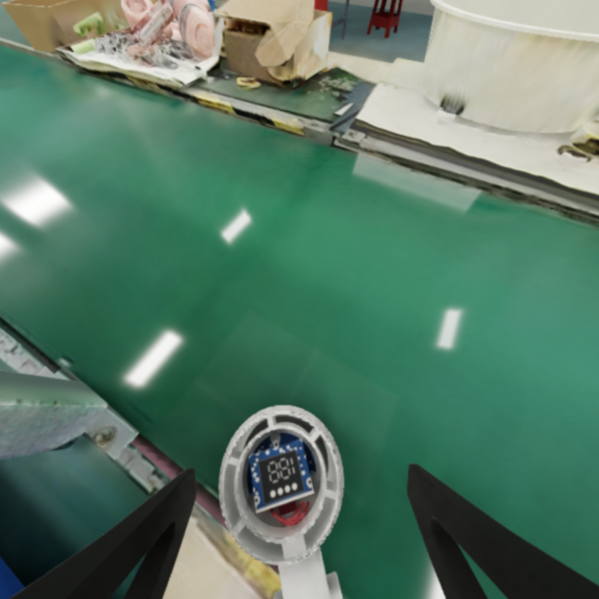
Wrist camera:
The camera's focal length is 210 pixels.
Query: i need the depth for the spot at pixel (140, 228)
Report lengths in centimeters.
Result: 22.7 centimetres
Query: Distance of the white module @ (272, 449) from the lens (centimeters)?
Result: 9.8 centimetres
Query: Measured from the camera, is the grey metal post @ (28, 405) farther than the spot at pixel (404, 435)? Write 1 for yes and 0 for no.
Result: 0
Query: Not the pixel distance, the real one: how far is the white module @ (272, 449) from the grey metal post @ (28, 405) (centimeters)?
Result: 11.9 centimetres
